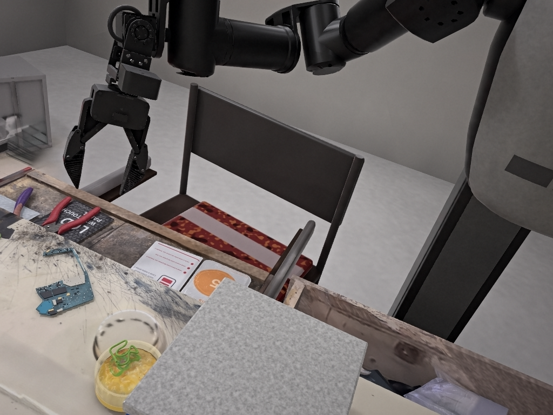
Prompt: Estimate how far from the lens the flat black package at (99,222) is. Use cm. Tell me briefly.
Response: Depth: 75.9 centimeters.

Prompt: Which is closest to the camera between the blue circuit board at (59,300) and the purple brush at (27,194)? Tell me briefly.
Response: Looks like the blue circuit board.

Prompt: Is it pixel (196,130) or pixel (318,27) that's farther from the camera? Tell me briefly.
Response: Pixel (196,130) is further.

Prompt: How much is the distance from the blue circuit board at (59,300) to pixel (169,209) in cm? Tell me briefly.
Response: Straight line: 84.2 centimeters.

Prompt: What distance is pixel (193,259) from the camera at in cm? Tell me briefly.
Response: Roughly 72.4 centimeters from the viewpoint.

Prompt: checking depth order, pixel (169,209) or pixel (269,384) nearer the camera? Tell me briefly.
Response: That would be pixel (269,384).

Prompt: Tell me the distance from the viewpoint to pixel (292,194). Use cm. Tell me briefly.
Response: Estimated at 120.6 centimeters.

